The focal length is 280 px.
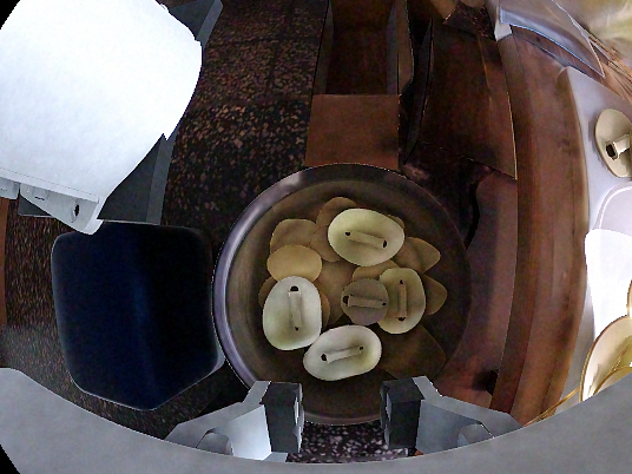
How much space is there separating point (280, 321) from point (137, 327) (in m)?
0.24

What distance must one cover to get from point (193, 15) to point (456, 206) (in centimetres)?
56.7

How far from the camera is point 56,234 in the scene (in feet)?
2.24

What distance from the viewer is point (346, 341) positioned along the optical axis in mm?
298

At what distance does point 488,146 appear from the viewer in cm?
42.9

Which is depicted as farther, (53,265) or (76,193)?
(53,265)

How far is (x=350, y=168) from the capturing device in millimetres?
260

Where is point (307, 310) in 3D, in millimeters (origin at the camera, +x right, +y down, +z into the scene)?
(-10, 81, 296)

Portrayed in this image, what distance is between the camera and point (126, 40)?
0.09 metres

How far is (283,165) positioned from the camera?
1.930 ft

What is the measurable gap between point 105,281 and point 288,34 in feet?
2.40

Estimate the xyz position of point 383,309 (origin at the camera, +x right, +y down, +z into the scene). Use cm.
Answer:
(7.7, 8.3, 30.1)

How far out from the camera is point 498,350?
489 mm

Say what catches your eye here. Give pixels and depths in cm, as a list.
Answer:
- pale oval slice (295, 314): 28.9 cm

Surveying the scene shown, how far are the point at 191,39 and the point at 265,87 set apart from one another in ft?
1.78

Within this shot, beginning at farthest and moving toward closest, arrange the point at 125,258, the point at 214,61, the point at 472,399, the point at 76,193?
the point at 214,61 → the point at 472,399 → the point at 125,258 → the point at 76,193

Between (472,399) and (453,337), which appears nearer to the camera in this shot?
(453,337)

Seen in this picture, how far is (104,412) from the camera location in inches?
24.15
